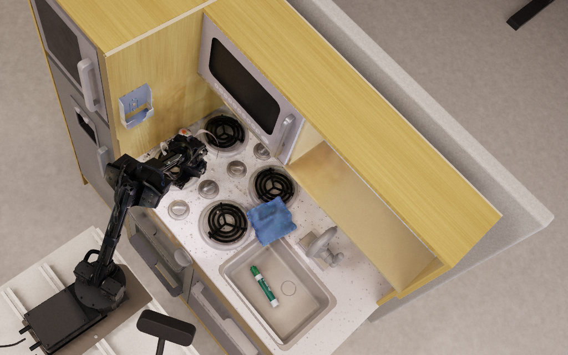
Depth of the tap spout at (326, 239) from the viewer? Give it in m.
1.19

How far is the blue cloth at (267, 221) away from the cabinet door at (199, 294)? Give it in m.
0.26

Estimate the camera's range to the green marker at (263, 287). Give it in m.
1.36

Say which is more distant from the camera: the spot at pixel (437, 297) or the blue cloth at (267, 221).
spot at pixel (437, 297)

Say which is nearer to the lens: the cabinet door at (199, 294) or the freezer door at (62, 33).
freezer door

